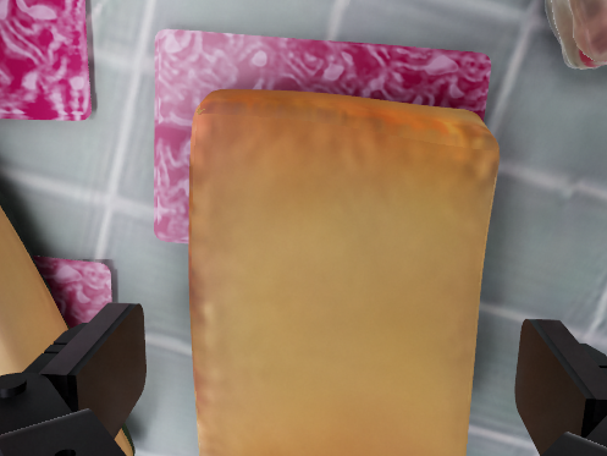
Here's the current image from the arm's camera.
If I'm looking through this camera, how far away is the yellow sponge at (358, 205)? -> About 147 mm.
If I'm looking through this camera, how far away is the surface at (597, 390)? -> About 106 mm.
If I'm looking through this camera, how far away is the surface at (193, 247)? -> About 151 mm.
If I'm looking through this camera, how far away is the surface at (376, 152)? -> About 144 mm.
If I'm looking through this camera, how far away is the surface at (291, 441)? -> About 162 mm.
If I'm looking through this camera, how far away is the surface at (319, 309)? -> About 151 mm.
